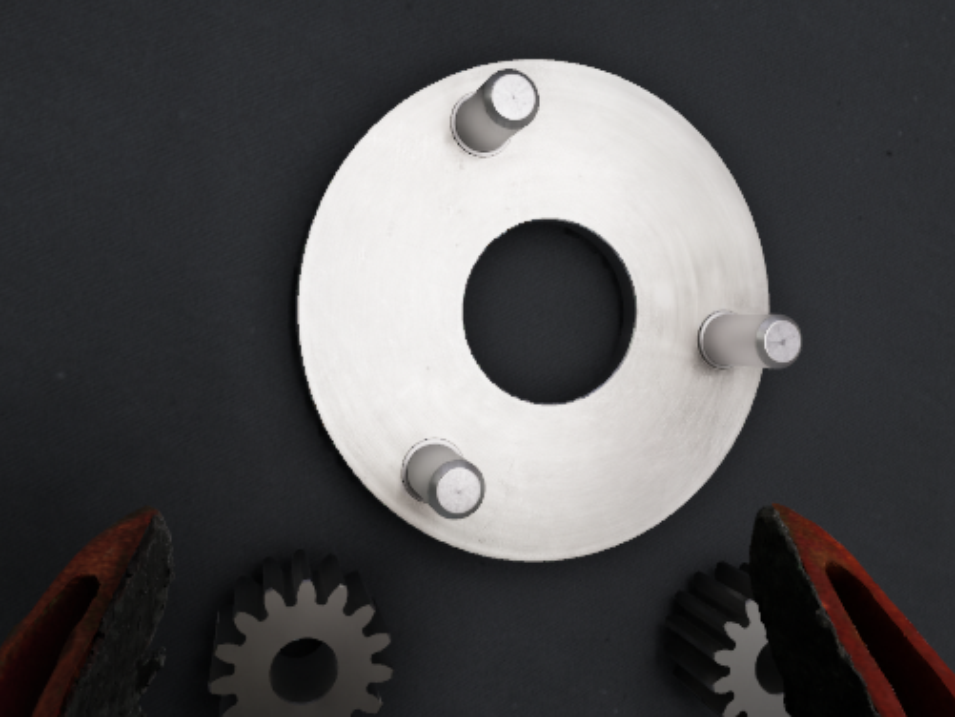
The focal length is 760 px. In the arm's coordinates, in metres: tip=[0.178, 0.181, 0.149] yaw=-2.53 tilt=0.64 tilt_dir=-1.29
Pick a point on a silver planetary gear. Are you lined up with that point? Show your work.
Silver planetary gear: pixel (344, 607)
Where the gripper would land if lowered vertically: (360, 451)
Gap right in the picture ≈ -0.005 m
Gap up in the picture ≈ -0.035 m
Picture right, in the arm's axes = (cos(yaw), sin(yaw)) = (cos(-2.53), sin(-2.53)) = (-0.819, -0.574)
Picture up, in the arm's axes = (-sin(yaw), cos(yaw)) = (0.574, -0.819)
Move = gap right · picture right + gap up · picture up = -0.005 · (-0.819, -0.574) + (-0.035) · (0.574, -0.819) = (-0.016, 0.032) m
New position = tip + move = (0.178, 0.181) + (-0.016, 0.032) = (0.162, 0.213) m
Distance to move = √((-0.016)² + 0.032²) = 0.036 m
Lined up (within 0.02 m)? 0.036 ≥ 0.02, so no
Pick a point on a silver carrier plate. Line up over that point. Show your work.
Silver carrier plate: pixel (439, 180)
Where the gripper would land if lowered vertically: (360, 451)
Gap right in the picture ≈ 0.021 m
Gap up in the picture ≈ 0.071 m
Picture right, in the arm's axes = (cos(yaw), sin(yaw)) = (cos(-2.53), sin(-2.53)) = (-0.819, -0.574)
Picture up, in the arm's axes = (-sin(yaw), cos(yaw)) = (0.574, -0.819)
Move = gap right · picture right + gap up · picture up = 0.021 · (-0.819, -0.574) + 0.071 · (0.574, -0.819) = (0.024, -0.070) m
New position = tip + move = (0.178, 0.181) + (0.024, -0.070) = (0.202, 0.111) m
Distance to move = √(0.024² + (-0.070)²) = 0.074 m
Lined up already (within 0.02 m)? 0.074 ≥ 0.02, so no
